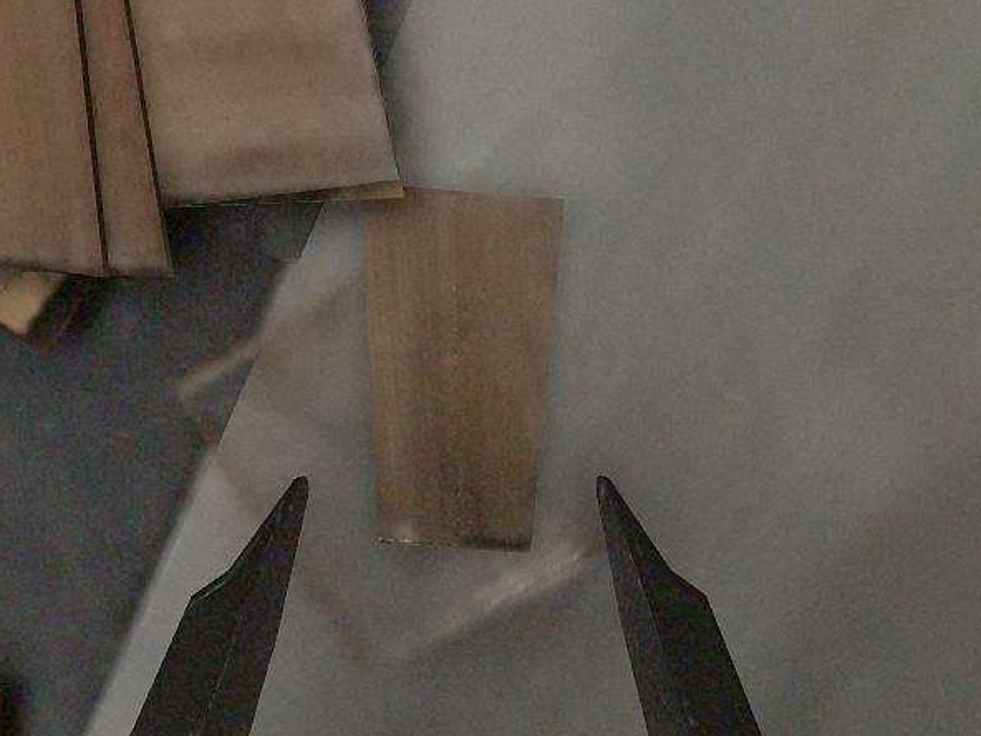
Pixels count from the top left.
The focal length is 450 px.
Q: Is pixel (623, 9) on the left or right of the gripper as seen in the photo?
A: right
Q: L/R offset to pixel (657, 484) from the tips?
A: right: 2.7 inches
Q: By how much should the gripper move forward to bring its tips level with the small wood offcut located at (464, 370)?
A: approx. 1.1 inches
Q: fingertips to pixel (657, 484), forward component along the gripper's pointing direction only?
A: approx. 0.5 inches
